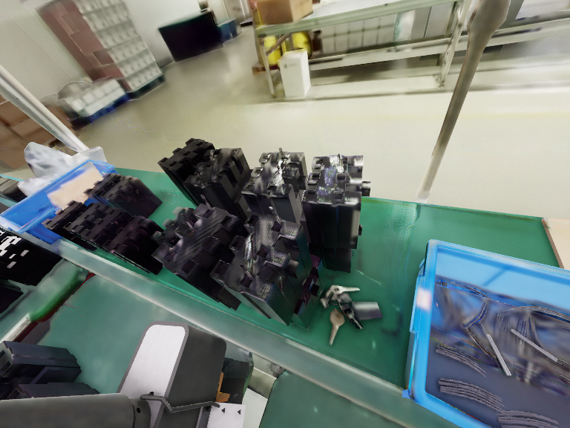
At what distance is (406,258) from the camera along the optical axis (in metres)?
0.462

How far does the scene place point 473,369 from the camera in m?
0.316

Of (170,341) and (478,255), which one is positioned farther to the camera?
(478,255)

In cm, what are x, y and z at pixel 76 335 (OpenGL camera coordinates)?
(-53.3, -31.1, -52.5)

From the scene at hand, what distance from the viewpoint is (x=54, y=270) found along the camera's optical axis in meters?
0.686

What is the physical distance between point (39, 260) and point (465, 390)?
1129 mm

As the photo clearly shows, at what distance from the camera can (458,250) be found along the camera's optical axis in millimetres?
350

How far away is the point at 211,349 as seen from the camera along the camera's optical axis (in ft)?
0.711

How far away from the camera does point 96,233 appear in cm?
55.1

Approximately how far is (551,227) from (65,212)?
127.4cm

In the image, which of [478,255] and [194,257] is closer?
[194,257]

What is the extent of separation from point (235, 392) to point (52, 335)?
1.891ft

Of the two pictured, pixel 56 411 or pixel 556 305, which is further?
pixel 556 305

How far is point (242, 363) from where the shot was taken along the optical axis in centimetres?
35.2

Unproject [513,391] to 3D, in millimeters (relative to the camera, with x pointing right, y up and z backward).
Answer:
(326, -254, -293)

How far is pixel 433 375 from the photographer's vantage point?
12.88 inches

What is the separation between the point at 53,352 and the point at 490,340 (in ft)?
2.840
